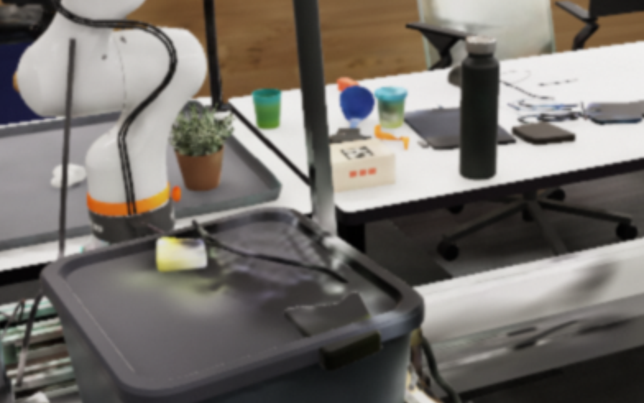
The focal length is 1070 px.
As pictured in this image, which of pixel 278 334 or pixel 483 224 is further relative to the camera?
pixel 483 224

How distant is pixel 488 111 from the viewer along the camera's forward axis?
77.39 inches

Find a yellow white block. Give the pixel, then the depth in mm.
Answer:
(179,249), 1327 mm

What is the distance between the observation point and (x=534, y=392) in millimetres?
2690

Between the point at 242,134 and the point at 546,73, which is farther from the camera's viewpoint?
the point at 546,73

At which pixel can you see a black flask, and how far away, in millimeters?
(472, 142), 1991 millimeters

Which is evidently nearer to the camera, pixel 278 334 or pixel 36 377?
pixel 278 334

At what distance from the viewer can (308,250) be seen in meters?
1.34

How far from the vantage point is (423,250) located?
3472 mm

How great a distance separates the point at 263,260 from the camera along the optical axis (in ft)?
4.35

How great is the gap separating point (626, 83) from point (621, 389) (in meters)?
0.77

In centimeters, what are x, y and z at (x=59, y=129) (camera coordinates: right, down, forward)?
(-57.1, -15.8, 235.6)

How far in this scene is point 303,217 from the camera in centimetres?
142.0

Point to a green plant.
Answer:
[204, 138]

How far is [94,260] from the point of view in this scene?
135.3 centimetres

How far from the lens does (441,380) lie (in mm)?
1648

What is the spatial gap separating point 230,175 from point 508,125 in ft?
2.11

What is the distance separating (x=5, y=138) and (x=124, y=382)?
1.38 metres

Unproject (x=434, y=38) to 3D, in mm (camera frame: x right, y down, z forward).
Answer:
(347, -502, 3273)

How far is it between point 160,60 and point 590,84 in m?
1.42
